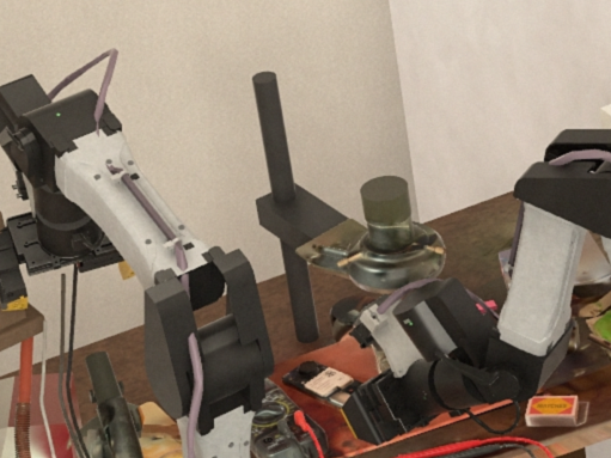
Q1. What's the depth to the black probe @ [446, 457], in m?
A1. 2.64

Q2. how far between the surface at [5, 123] and the dark hot air handle @ [120, 417]
In m, please.
A2. 0.40

Q3. I want to know how far the surface at [151, 427] is from the black circuit board @ [319, 389]. In m, please.
A3. 0.18

Q4. What distance separates the surface at [97, 234] from the camera, in m?
A4. 2.38

Q5. The dark hot air handle @ [120, 417] — depth, in m?
A5. 2.60

